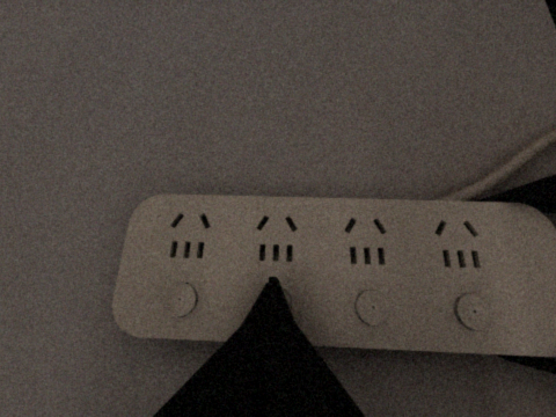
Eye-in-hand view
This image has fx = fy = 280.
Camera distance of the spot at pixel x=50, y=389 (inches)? 5
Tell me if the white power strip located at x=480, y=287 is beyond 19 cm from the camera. no
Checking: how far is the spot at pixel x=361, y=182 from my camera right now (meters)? 0.17
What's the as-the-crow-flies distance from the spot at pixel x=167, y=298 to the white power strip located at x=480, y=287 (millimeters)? 137
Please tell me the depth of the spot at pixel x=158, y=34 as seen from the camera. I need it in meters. 0.22
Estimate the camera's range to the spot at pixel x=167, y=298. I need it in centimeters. 12
